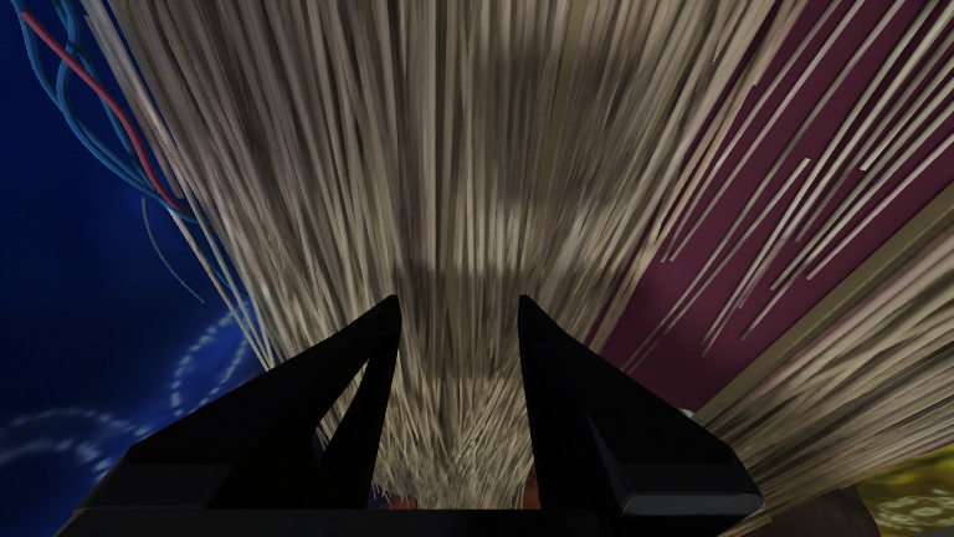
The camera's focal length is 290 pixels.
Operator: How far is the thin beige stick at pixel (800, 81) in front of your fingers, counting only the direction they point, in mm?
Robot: ~8 mm
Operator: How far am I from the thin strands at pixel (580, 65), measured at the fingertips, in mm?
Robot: ~86 mm
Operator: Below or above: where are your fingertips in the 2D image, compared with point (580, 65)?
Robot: below
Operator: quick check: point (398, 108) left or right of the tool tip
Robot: left
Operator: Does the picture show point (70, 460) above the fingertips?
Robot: no
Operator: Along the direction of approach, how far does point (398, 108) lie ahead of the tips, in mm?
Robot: ~8 mm
